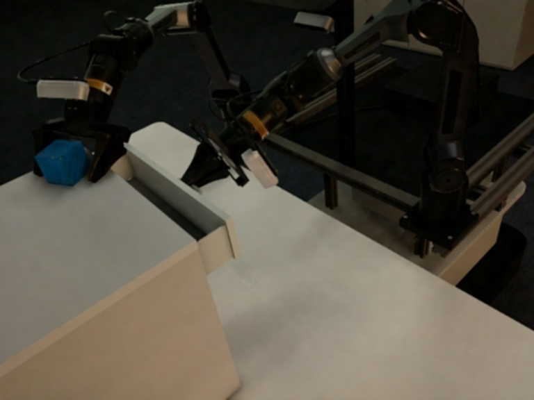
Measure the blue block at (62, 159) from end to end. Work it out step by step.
True span ≈ 7.8 cm
Edges: (53, 141), (75, 184)
Span in the image = sqrt((75 - 53)^2 + (184 - 141)^2) = 48 px
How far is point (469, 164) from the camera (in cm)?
112.4
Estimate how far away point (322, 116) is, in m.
1.41
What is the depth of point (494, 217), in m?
1.40
